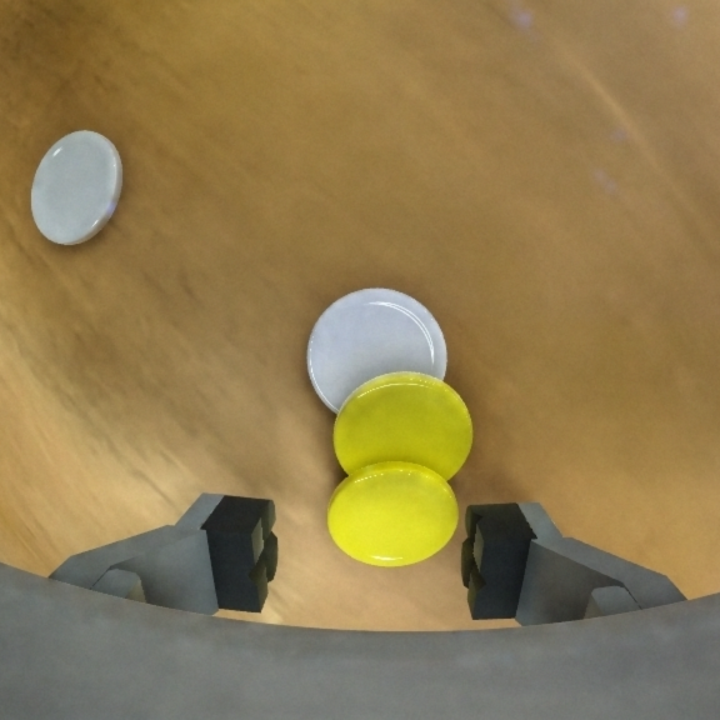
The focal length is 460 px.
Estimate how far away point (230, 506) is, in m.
0.081
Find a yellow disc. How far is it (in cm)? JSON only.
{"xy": [420, 504], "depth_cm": 9.7}
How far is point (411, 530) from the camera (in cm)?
10.0
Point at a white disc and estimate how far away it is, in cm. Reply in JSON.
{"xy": [81, 159], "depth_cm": 9.1}
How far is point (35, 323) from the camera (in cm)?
10.2
